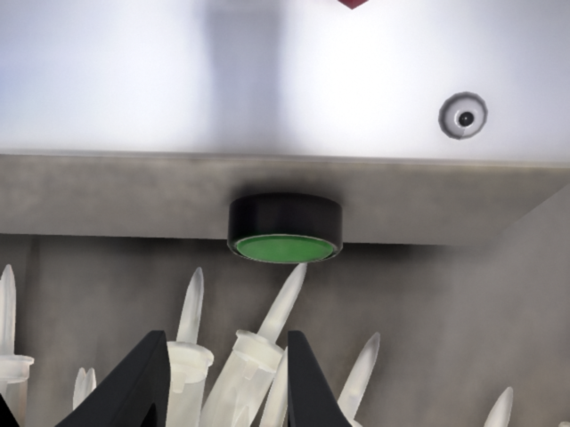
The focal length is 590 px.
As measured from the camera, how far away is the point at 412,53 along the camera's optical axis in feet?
0.37

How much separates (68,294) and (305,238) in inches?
4.03

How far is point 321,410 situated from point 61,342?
5.13 inches

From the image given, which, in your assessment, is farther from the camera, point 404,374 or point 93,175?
point 404,374

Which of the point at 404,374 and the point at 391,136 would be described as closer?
the point at 391,136

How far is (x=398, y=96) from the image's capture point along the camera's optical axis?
0.377 ft

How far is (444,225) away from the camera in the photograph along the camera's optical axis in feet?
0.54

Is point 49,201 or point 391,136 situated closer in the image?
point 391,136

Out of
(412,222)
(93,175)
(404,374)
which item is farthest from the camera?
(404,374)

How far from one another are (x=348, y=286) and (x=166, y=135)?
0.10 metres

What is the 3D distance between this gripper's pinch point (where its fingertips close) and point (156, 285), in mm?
80

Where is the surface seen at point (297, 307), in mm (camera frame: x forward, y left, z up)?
(200, -4, -32)

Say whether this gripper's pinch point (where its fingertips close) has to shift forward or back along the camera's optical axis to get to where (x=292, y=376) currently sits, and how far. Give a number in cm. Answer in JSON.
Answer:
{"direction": "back", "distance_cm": 2.5}

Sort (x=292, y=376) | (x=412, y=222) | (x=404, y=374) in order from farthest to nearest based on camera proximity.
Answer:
(x=404, y=374) → (x=412, y=222) → (x=292, y=376)

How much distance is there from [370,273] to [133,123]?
11.1 centimetres

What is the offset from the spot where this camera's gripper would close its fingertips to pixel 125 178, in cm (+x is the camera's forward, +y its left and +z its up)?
(0.4, 2.3, 3.8)

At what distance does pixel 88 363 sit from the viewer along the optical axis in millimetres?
194

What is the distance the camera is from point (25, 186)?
0.14m

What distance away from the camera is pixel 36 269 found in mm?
204

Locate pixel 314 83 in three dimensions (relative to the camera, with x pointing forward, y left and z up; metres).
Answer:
(0.114, -0.006, 0.025)

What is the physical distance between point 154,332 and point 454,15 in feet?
0.28

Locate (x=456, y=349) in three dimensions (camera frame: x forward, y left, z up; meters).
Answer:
(0.195, -0.056, -0.045)

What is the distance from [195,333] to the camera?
177mm

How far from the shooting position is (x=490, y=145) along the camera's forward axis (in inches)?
4.66

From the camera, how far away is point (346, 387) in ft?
0.56

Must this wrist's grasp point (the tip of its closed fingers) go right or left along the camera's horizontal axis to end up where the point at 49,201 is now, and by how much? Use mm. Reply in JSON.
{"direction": "left", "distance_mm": 48}
